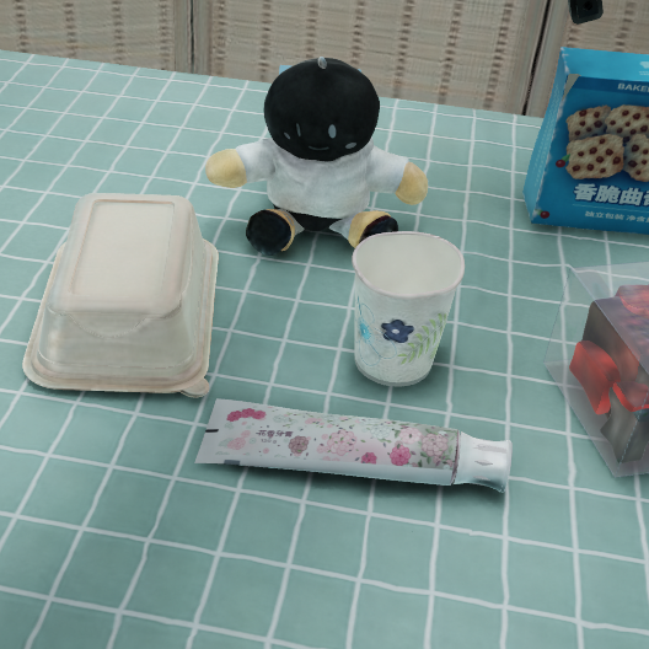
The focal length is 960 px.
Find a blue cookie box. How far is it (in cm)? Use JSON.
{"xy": [597, 123], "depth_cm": 74.2}
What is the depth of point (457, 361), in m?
0.664
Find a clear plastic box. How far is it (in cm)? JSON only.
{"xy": [628, 381], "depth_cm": 55.9}
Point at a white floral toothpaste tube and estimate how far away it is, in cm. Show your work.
Pixel: (428, 457)
Opposite edges: (205, 430), (459, 453)
Apparent span = sqrt((459 - 205)**2 + (453 - 430)**2) = 255 px
True span ~ 15.6 cm
Distance = focal length * true span / apparent span = 960 * 15.6 / 255 = 58.7 cm
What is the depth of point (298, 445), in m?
0.569
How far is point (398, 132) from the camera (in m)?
0.920
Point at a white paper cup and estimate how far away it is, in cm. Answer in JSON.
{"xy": [407, 296], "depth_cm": 58.1}
